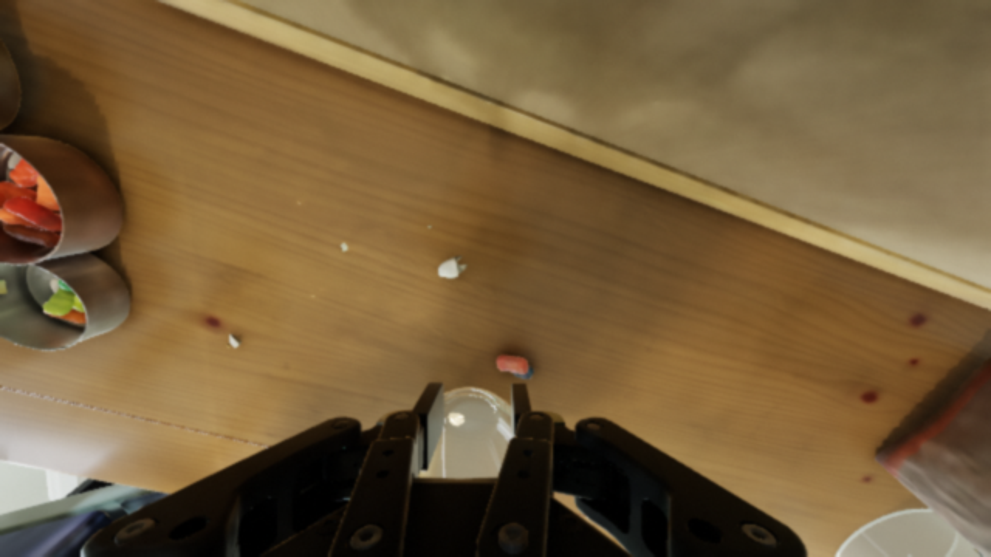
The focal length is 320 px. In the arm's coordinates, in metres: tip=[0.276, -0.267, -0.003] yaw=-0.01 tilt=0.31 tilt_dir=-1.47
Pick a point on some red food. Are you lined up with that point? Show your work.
Red food: pixel (27, 206)
Where the gripper would land: (479, 319)
Offset right in the picture ~ -0.266 m
Offset up in the picture ~ 0.088 m
Picture right, in the arm's axes = (cos(yaw), sin(yaw)) = (cos(-0.01), sin(-0.01)) = (1.000, -0.010)
Picture up, in the arm's axes = (-sin(yaw), cos(yaw)) = (0.010, 1.000)
Move = offset right * picture right + offset up * picture up = -0.266 * (1.000, -0.010) + 0.088 * (0.010, 1.000) = (-0.265, 0.091) m
New position = tip + move = (0.276, -0.267) + (-0.265, 0.091) = (0.011, -0.176) m
Length of the move = sqrt((-0.265)**2 + 0.091**2) = 0.280 m
Lined up (within 0.02 m)? 0.280 >= 0.02, so no
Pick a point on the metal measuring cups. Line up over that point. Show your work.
Metal measuring cups: pixel (27, 280)
Where the gripper would land: (479, 319)
Offset right in the picture ~ -0.303 m
Offset up in the picture ~ 0.039 m
Picture right, in the arm's axes = (cos(yaw), sin(yaw)) = (cos(-0.01), sin(-0.01)) = (1.000, -0.010)
Picture up, in the arm's axes = (-sin(yaw), cos(yaw)) = (0.010, 1.000)
Move = offset right * picture right + offset up * picture up = -0.303 * (1.000, -0.010) + 0.039 * (0.010, 1.000) = (-0.303, 0.042) m
New position = tip + move = (0.276, -0.267) + (-0.303, 0.042) = (-0.027, -0.225) m
Length of the move = sqrt((-0.303)**2 + 0.042**2) = 0.306 m
Lined up already (within 0.02 m)? 0.306 >= 0.02, so no
